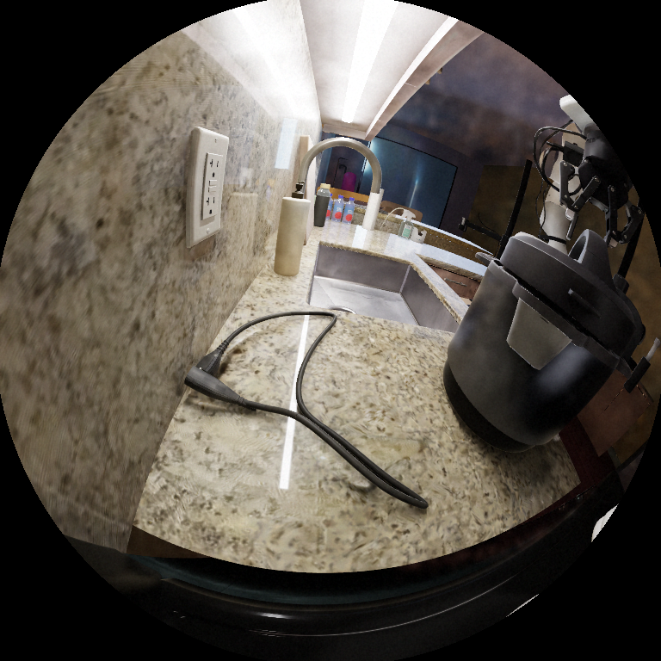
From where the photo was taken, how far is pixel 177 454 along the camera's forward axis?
0.162 m

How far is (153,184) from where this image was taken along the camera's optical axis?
0.105m

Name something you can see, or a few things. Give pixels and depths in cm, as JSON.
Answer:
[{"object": "power cord", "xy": [204, 381], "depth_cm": 20.7}, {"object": "white cylinder", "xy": [374, 199], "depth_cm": 121.5}, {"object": "dark bottle", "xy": [320, 206], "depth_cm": 102.0}, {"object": "white soap bottle", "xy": [293, 212], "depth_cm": 42.4}, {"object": "pressure cooker lid", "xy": [531, 260], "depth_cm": 16.8}]

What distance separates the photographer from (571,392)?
138mm

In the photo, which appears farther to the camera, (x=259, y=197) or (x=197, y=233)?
(x=259, y=197)

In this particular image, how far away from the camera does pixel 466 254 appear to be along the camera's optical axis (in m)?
1.515

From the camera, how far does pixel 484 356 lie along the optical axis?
222 millimetres

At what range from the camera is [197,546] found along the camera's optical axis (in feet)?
0.335

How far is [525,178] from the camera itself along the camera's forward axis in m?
0.613

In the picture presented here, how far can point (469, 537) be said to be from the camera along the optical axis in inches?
5.25

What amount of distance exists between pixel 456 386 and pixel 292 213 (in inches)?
16.77

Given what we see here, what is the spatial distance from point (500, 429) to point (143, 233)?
38.5 centimetres

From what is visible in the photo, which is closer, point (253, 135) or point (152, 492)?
point (152, 492)

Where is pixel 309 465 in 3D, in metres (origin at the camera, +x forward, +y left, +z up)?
(0.191, 0.020, -0.126)

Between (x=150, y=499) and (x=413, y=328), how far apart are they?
47.6 centimetres

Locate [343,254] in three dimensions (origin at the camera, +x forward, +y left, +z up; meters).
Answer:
(0.890, -0.053, 0.304)

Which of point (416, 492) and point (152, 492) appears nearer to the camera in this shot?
point (152, 492)

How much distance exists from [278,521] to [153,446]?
0.425 feet
